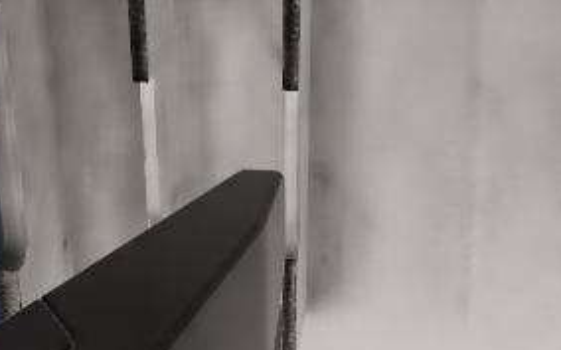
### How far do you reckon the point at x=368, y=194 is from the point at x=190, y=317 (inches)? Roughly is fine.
About 3in apart.

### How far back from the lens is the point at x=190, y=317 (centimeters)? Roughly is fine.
8cm.

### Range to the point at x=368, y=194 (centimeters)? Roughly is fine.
About 15cm from the camera.

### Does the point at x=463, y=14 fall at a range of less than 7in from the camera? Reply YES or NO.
YES

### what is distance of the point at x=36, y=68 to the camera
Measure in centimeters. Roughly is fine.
It's 14cm away.

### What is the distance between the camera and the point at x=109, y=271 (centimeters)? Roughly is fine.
8cm, roughly.

